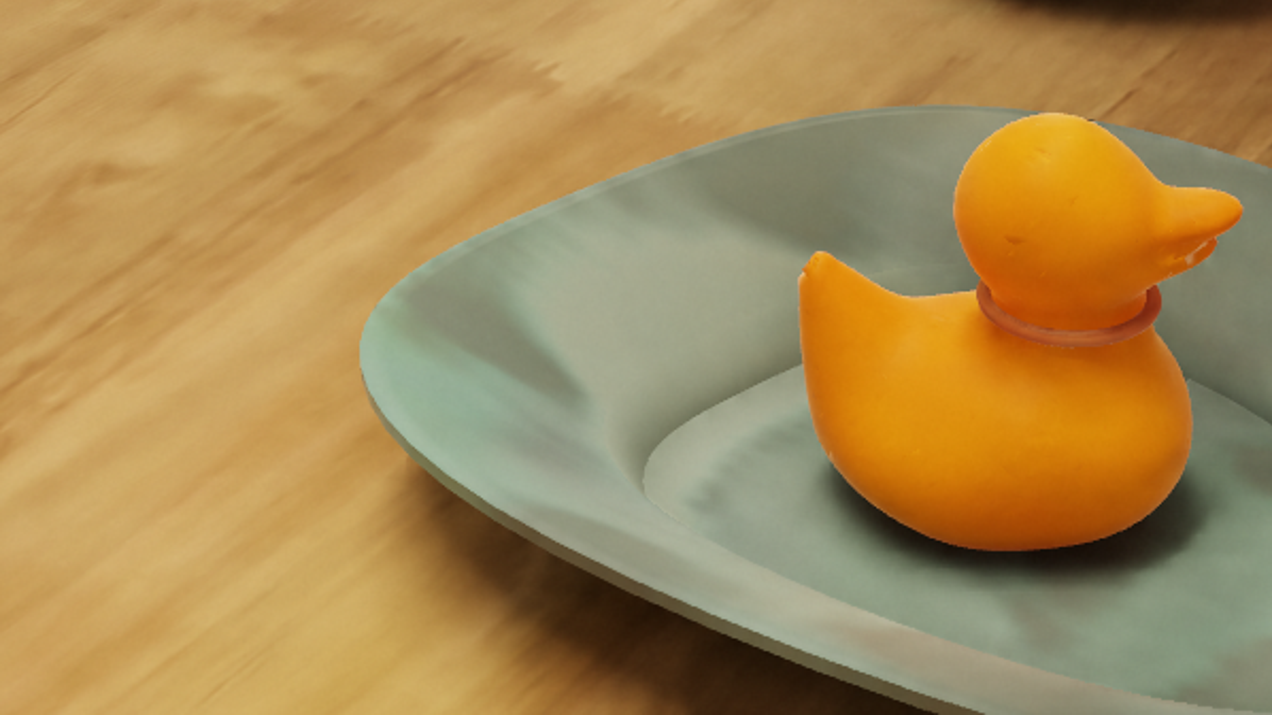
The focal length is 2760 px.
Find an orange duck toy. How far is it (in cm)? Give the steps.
Position in the image: (966, 405)
Opposite edges: (954, 544), (1049, 113)
Apparent size = √((1049 − 954)² + (544 − 113)²) = 441 px
Real size ≈ 5.3 cm
Distance from the camera = focal length × real size / apparent size = 2760 × 5.3 / 441 = 33.2 cm
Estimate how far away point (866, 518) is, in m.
0.342
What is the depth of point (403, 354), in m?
0.338
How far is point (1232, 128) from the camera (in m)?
0.439
